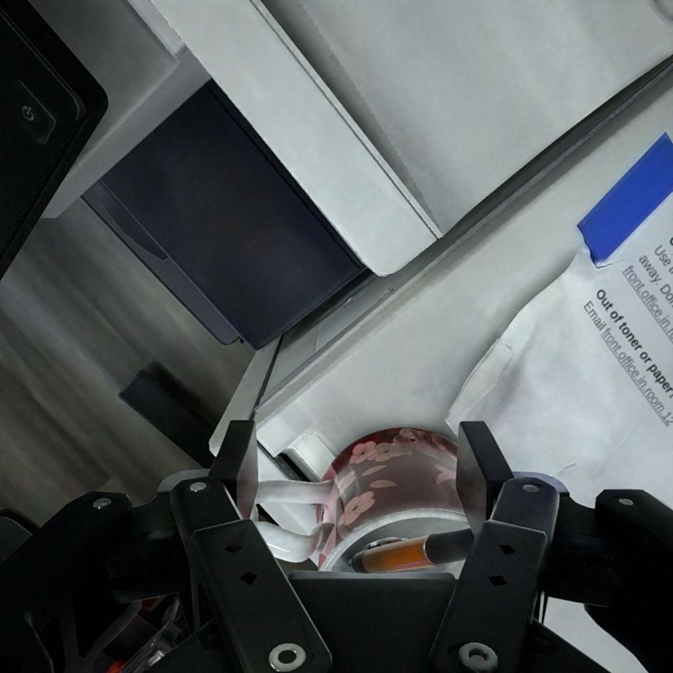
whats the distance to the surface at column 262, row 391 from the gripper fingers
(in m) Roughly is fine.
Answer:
~0.23 metres
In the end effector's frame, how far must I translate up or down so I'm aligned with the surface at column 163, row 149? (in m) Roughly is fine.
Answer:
up by 0.09 metres
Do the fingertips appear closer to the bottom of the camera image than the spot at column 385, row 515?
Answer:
no
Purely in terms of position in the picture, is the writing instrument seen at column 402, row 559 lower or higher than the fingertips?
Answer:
lower
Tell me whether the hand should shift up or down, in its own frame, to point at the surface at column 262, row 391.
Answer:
down
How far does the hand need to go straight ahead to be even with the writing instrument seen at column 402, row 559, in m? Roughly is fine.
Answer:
~0.07 metres
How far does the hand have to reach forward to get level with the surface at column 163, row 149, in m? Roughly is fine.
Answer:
~0.30 metres
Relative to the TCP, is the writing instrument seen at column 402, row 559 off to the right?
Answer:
yes
